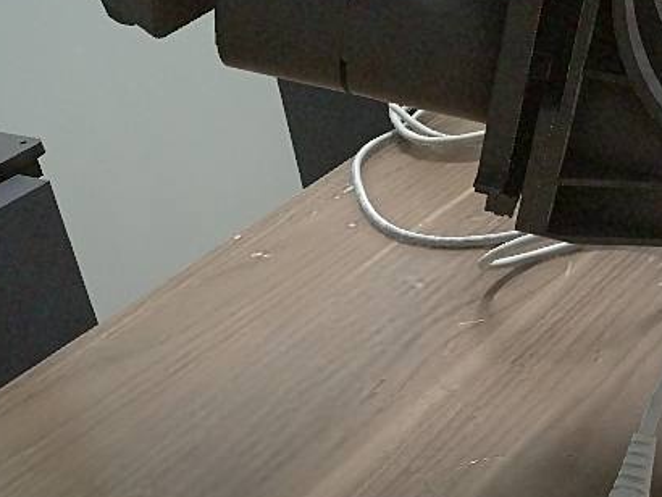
Seen from the camera, of the point at (x=284, y=18) and the point at (x=407, y=355) the further one is the point at (x=407, y=355).
Of the point at (x=173, y=120) and the point at (x=168, y=296), nearest the camera position is the point at (x=168, y=296).
The camera sees the point at (x=118, y=388) at a depth of 24.2 in.
A string stretched from the point at (x=284, y=18) to the point at (x=651, y=371) would measure 8.5 in.
In this photo, of the point at (x=10, y=25) and the point at (x=651, y=371), the one closer to the camera is the point at (x=651, y=371).
distance from the point at (x=173, y=120) to the point at (x=168, y=296) is roughly 45.8 in
